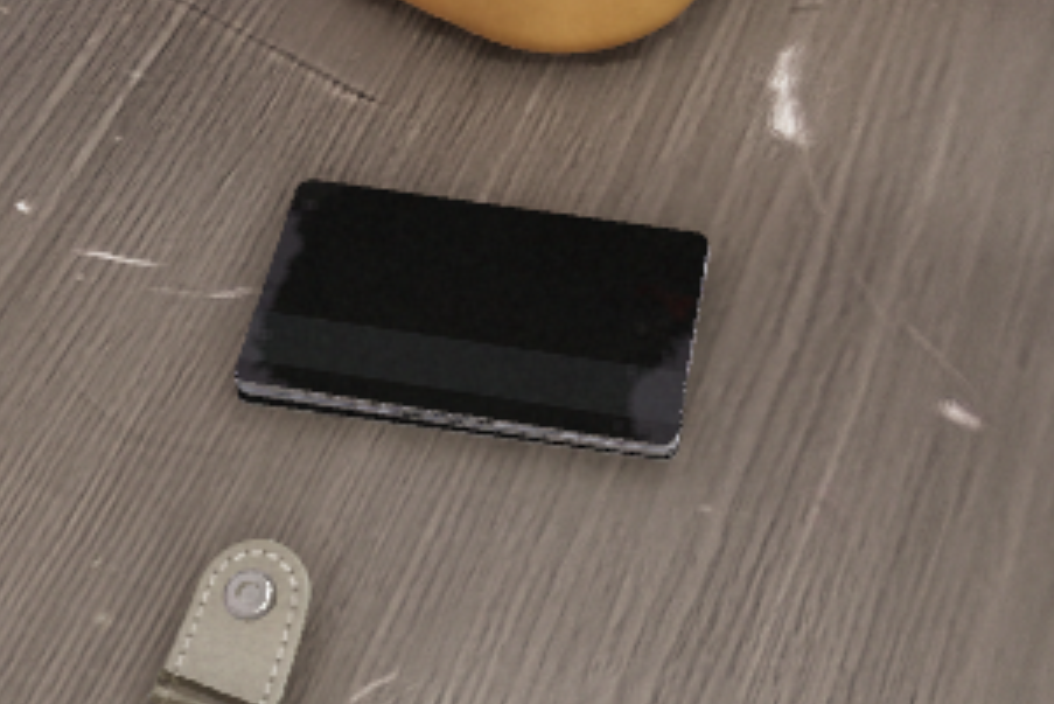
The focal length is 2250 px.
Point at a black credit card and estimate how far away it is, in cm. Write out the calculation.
Pixel: (625, 309)
Edges: (266, 277), (692, 342)
Size in the image = sqrt((692 - 266)^2 + (342 - 277)^2) = 431 px
True size: about 8.5 cm
Depth = focal length * true size / size in the image = 2250 * 8.5 / 431 = 44.4 cm
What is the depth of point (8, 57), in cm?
50.3
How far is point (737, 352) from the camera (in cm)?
44.1
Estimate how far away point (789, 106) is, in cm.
48.8
